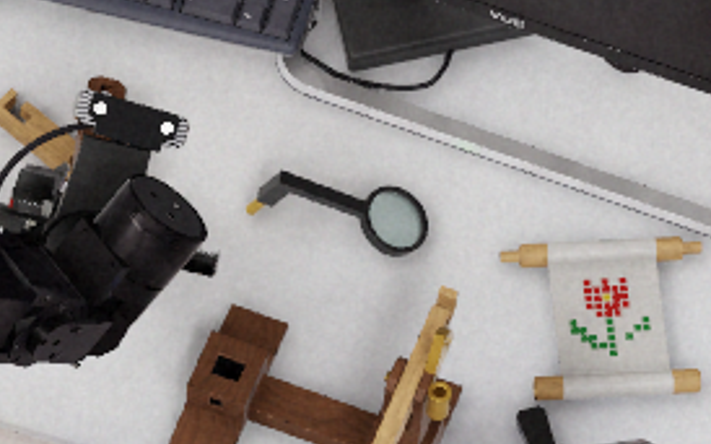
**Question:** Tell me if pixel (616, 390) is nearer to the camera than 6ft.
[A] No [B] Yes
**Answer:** [A]

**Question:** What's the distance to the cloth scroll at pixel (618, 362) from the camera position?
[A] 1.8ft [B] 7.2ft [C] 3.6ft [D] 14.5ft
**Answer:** [D]

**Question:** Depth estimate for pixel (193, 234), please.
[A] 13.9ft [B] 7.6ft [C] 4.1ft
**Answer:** [A]

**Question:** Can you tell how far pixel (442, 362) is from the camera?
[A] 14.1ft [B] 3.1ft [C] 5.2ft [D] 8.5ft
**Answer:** [A]

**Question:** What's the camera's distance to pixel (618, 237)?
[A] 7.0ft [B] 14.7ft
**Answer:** [B]

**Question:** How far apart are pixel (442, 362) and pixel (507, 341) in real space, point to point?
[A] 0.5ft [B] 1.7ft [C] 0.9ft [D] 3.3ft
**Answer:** [A]

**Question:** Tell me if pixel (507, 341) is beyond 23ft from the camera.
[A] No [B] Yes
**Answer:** [A]

